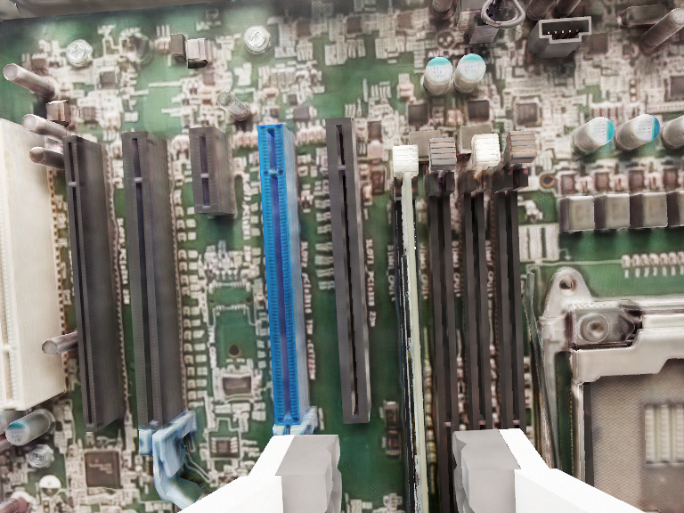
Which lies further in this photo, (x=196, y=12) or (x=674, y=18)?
(x=196, y=12)

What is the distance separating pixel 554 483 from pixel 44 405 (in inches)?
6.08

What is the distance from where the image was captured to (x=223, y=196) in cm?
11.4

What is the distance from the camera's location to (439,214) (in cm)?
11.1

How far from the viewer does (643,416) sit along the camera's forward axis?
105 mm

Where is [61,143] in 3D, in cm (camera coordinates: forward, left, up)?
(12.9, 9.1, 3.7)

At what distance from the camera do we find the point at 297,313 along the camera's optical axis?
0.114m

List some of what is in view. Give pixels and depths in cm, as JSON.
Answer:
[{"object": "green ram", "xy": [414, 356], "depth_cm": 8.3}]

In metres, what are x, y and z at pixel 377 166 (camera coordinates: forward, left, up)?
(0.115, -0.012, 0.028)

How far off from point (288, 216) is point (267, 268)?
1.6 cm

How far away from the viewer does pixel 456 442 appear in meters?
0.076

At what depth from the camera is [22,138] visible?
12.2cm

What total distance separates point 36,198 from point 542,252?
160 millimetres

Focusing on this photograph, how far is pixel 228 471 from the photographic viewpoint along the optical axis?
12.6 cm

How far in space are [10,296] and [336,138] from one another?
106mm

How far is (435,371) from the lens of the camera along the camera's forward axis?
11.4cm

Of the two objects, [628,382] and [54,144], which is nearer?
[628,382]
